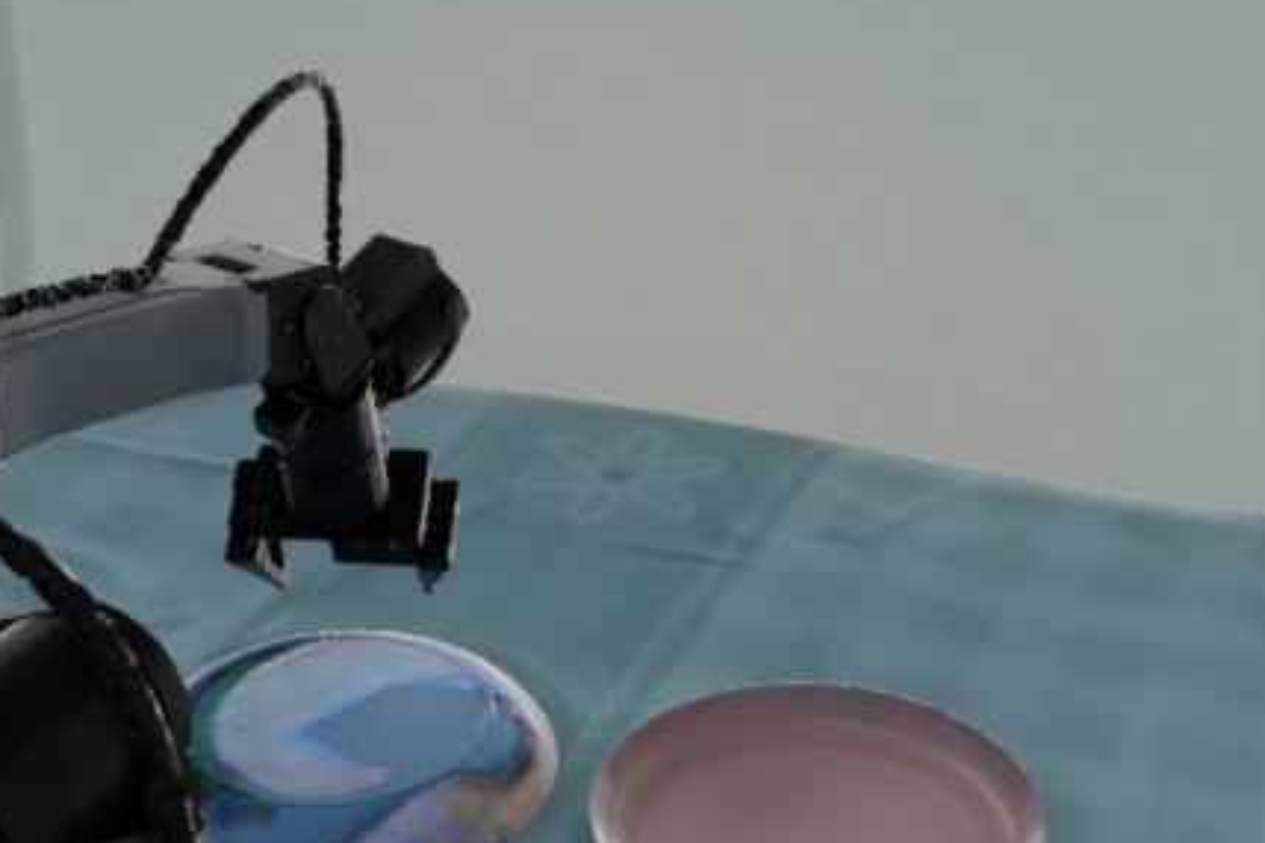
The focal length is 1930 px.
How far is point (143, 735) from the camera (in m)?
0.510
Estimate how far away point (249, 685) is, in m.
1.156
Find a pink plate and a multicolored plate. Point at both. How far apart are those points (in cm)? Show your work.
Pink plate: at (933, 841), depth: about 108.0 cm
Multicolored plate: at (381, 735), depth: about 111.2 cm
Difference across the image: about 31.8 cm
Depth difference = 111.2 - 108.0 = 3.2 cm
Distance = sqrt(difference across the image^2 + depth difference^2) = sqrt(31.8^2 + 3.2^2) = 32.0 cm
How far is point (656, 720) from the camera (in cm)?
113.5
